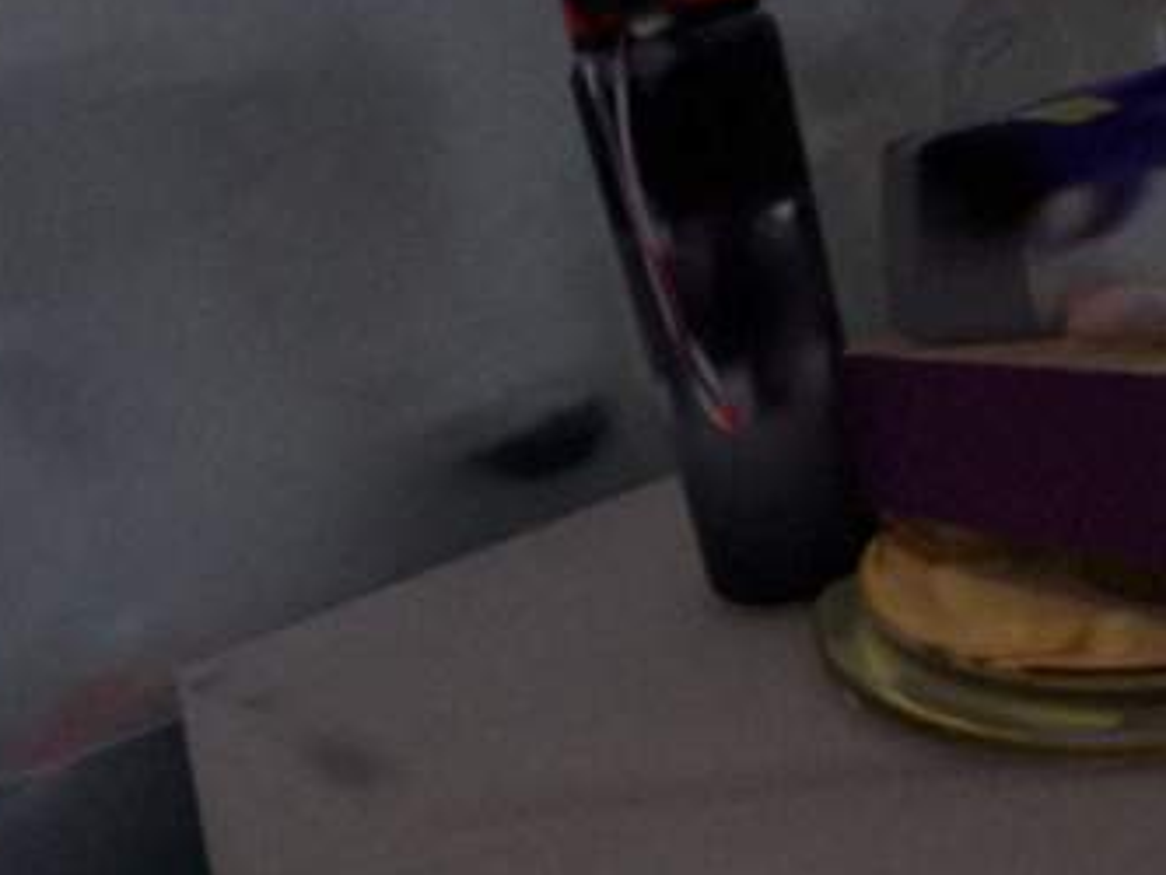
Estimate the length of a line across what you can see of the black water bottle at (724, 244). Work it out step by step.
Real size ≈ 8.0 cm
Endpoints: (620, 267), (820, 224)
Apparent size = √((820 - 620)² + (267 - 224)²) = 205 px
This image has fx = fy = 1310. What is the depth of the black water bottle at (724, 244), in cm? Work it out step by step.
Depth = focal length · real size / apparent size = 1310 · 8.0 / 205 = 51.1 cm
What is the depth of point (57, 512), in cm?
64.1
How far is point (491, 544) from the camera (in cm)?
74.2
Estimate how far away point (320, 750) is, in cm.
53.9
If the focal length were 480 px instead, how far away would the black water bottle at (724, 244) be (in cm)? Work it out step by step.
Depth = focal length · real size / apparent size = 480 · 8.0 / 205 = 18.7 cm
